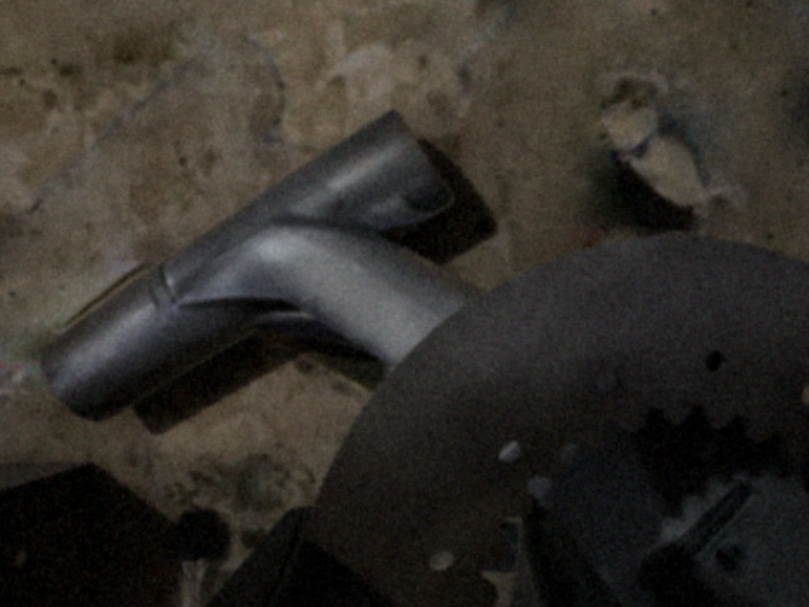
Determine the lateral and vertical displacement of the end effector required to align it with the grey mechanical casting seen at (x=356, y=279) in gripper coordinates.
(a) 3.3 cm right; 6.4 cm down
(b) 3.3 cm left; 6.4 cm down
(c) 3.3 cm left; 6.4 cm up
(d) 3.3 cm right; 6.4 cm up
b
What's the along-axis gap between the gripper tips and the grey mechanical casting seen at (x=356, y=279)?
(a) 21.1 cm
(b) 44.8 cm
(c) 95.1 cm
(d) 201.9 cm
a
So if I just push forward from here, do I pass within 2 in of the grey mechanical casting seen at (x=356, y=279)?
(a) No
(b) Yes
a
